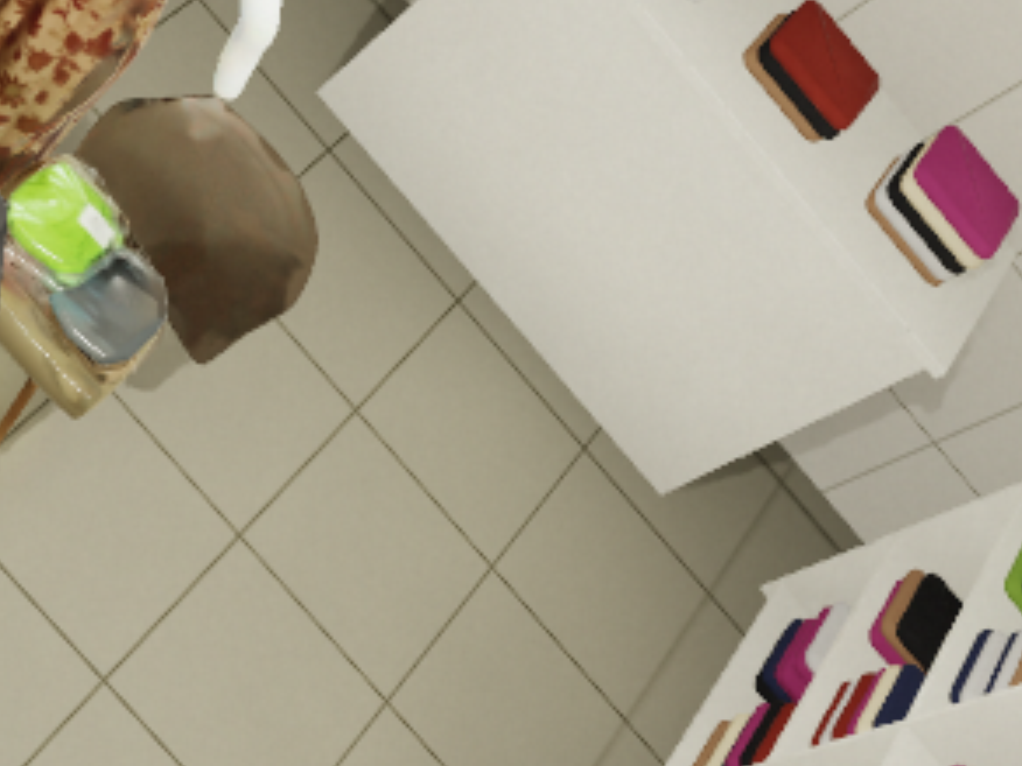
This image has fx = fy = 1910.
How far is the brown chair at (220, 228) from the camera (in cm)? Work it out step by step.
True size ≈ 48.0 cm
Edges: (147, 98), (272, 320)
Apparent size = √((272 − 147)² + (320 − 98)²) = 255 px
Depth = focal length × true size ÷ apparent size = 1910 × 48.0 ÷ 255 = 359.5 cm
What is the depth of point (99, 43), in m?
3.045
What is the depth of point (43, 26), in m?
2.983
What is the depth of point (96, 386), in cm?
328.8
